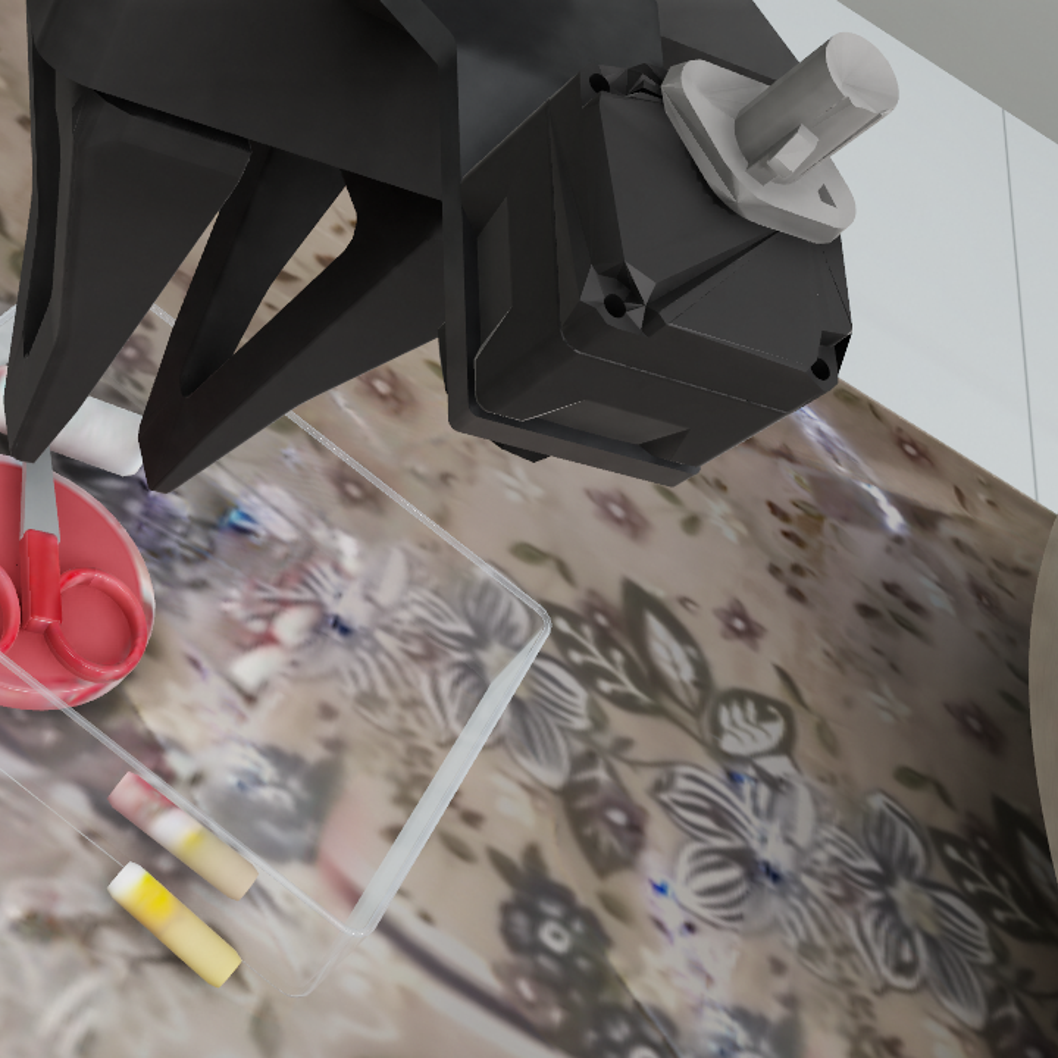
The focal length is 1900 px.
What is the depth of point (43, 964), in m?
0.26
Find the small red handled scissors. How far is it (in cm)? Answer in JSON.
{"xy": [38, 560], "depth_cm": 29.1}
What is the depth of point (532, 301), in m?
0.15
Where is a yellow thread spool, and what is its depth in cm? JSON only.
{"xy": [213, 958], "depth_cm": 26.8}
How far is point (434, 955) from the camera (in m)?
0.29
